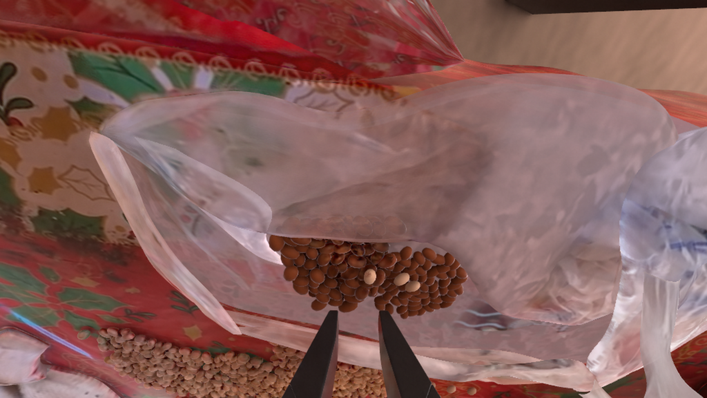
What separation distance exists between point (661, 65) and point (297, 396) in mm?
1233

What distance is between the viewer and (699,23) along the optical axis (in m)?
0.708

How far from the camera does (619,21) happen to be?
2.321 feet

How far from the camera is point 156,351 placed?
191mm

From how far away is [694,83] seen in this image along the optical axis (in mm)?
792

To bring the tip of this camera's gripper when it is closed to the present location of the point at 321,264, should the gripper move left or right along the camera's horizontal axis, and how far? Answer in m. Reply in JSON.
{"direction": "left", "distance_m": 0.018}

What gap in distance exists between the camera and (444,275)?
14.3 cm

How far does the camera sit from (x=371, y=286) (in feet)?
0.461

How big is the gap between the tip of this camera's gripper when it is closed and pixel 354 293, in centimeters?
2.8

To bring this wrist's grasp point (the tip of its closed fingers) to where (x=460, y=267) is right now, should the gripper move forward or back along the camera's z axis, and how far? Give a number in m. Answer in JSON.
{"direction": "forward", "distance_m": 0.025}

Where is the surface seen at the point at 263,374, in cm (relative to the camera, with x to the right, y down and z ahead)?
(-7.5, 14.5, 21.6)

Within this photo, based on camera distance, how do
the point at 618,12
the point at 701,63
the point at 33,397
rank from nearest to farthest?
1. the point at 33,397
2. the point at 618,12
3. the point at 701,63

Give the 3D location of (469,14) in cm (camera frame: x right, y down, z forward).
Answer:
(31.0, -49.5, 70.2)

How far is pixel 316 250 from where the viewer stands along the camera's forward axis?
130mm

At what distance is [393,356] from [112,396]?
308 mm

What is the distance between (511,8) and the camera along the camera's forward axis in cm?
69.4

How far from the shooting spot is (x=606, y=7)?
0.475 meters

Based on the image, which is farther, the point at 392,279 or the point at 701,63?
the point at 701,63

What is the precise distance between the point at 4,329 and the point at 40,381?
0.060 meters

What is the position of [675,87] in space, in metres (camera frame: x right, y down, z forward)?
(0.984, -0.341, 0.799)

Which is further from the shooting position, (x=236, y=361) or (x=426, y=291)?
(x=236, y=361)

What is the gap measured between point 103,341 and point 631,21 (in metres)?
1.215

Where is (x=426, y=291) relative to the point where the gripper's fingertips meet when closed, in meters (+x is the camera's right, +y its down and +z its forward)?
(0.040, 0.002, 0.034)

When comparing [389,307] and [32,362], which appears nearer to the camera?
[389,307]

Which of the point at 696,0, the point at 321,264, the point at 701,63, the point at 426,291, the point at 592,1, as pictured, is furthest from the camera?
the point at 701,63

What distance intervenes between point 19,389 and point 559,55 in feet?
3.821
